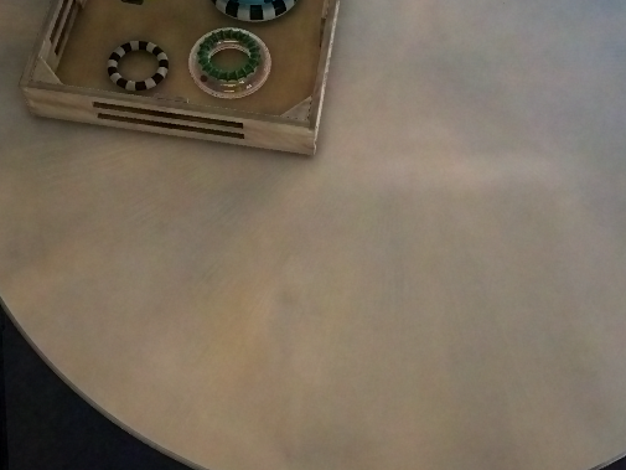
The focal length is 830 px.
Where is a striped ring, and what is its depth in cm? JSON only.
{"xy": [125, 86], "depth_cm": 84.2}
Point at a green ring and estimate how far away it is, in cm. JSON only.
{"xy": [248, 66], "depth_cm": 84.5}
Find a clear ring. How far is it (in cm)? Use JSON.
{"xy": [241, 87], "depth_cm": 84.5}
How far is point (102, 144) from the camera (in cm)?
82.1
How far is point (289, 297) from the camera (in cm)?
77.2
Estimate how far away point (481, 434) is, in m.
0.735
